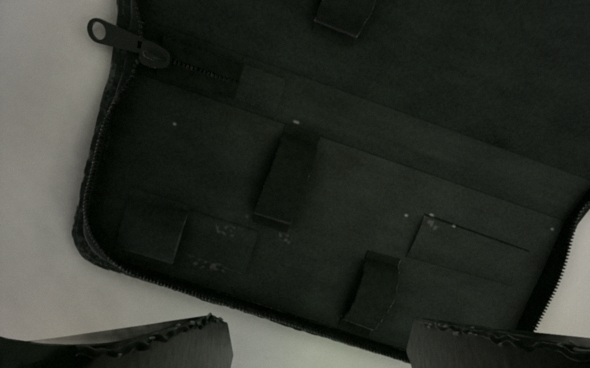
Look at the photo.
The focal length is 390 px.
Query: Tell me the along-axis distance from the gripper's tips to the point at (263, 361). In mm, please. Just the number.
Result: 63
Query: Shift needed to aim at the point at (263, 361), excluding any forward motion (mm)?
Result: 22 to the left; 100 down
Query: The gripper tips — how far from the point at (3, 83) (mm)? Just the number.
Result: 165
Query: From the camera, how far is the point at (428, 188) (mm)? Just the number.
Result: 181
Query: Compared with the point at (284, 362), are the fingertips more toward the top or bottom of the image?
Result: top
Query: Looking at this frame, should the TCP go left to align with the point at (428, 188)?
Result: nope
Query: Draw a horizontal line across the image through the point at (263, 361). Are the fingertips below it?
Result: nope
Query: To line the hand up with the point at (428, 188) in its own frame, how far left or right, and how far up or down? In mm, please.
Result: 55 to the right; 11 down
